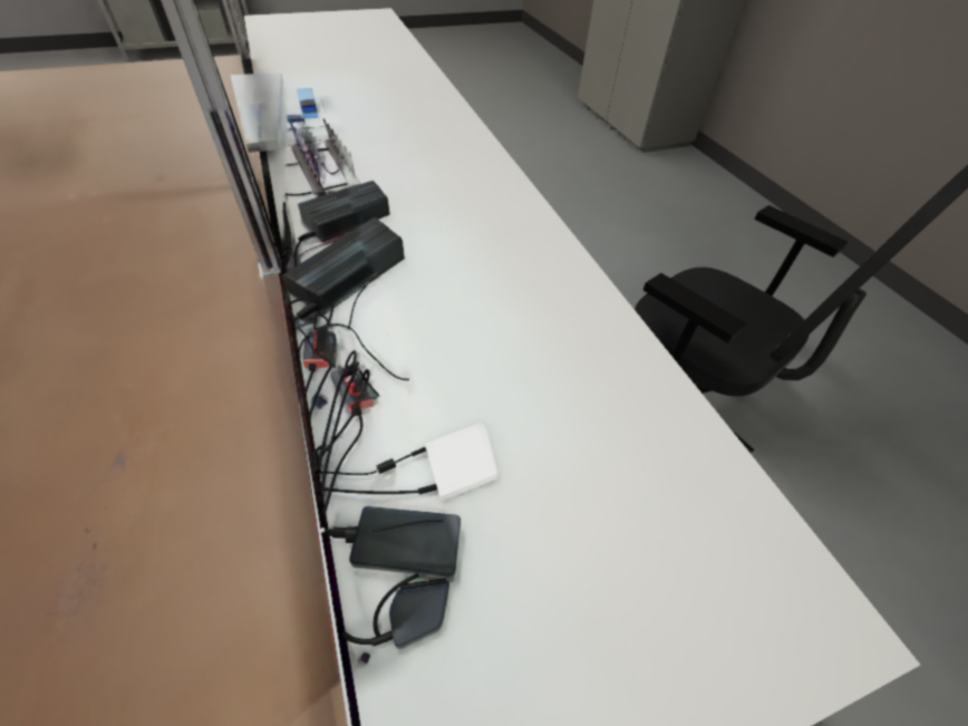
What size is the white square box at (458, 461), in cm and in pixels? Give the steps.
Real span ~ 11.4 cm
Opposite edges: (431, 472), (491, 450)
Span in the image = sqrt((491 - 431)**2 + (472 - 450)**2) = 64 px
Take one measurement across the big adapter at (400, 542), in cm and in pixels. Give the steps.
Real span ~ 15.7 cm
Opposite edges: (354, 538), (458, 548)
Span in the image = sqrt((458 - 354)**2 + (548 - 538)**2) = 104 px
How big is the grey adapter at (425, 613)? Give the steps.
Real span ~ 7.8 cm
Opposite edges: (390, 620), (446, 610)
Span in the image = sqrt((446 - 390)**2 + (620 - 610)**2) = 57 px
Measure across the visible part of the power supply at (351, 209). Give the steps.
Real span ~ 23.0 cm
Opposite edges: (305, 224), (387, 198)
Span in the image = sqrt((387 - 305)**2 + (224 - 198)**2) = 86 px
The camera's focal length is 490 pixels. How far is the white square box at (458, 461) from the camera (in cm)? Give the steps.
Depth = focal length * real span / span in the image = 490 * 11.4 / 64 = 87.3 cm
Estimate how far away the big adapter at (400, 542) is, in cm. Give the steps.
Depth = focal length * real span / span in the image = 490 * 15.7 / 104 = 74.0 cm
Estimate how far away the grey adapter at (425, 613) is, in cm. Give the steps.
Depth = focal length * real span / span in the image = 490 * 7.8 / 57 = 67.1 cm
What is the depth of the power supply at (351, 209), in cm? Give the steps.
Depth = focal length * real span / span in the image = 490 * 23.0 / 86 = 131.0 cm
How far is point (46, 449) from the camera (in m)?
0.844
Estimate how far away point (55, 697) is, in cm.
62.0
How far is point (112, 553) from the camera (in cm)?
73.7
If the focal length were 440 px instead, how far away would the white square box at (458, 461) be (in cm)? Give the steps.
Depth = focal length * real span / span in the image = 440 * 11.4 / 64 = 78.4 cm
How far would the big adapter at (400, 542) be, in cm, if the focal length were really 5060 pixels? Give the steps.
Depth = focal length * real span / span in the image = 5060 * 15.7 / 104 = 763.9 cm
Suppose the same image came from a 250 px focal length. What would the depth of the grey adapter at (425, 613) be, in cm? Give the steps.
Depth = focal length * real span / span in the image = 250 * 7.8 / 57 = 34.2 cm
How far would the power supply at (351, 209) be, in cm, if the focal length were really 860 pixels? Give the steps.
Depth = focal length * real span / span in the image = 860 * 23.0 / 86 = 230.0 cm
